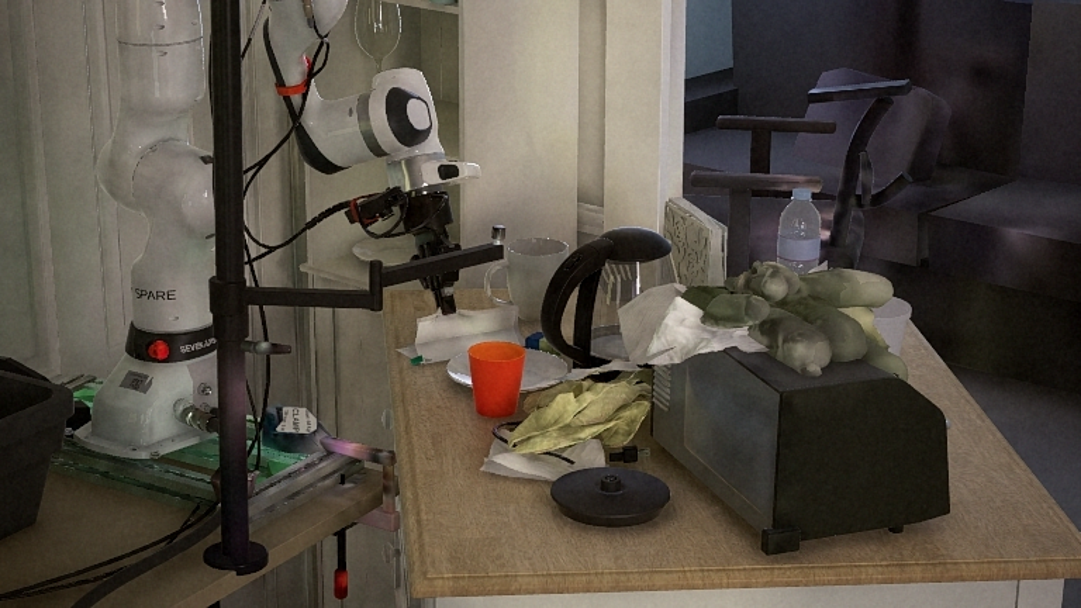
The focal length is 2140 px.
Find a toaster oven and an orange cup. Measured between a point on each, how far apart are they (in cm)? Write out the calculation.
Toaster oven: at (767, 415), depth ≈ 247.2 cm
Orange cup: at (497, 383), depth ≈ 286.0 cm
Gap across the image ≈ 32.0 cm
Depth gap = 286.0 - 247.2 = 38.8 cm
Distance = sqrt(gap across the image^2 + depth gap^2) = sqrt(32.0^2 + 38.8^2) = 50.3 cm
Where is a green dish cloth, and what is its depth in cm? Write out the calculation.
Pixel: (605, 404)
Edge pixels: (519, 425), (650, 403)
Span in pixels = sqrt((650 - 519)^2 + (425 - 403)^2) = 133 px
Real span ≈ 17.1 cm
Distance from the camera = focal length * real span / span in pixels = 2140 * 17.1 / 133 = 275.1 cm
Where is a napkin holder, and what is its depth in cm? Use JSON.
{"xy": [715, 265], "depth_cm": 319.0}
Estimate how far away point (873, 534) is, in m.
2.56
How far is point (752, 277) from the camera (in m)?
2.56
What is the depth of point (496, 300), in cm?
325.1
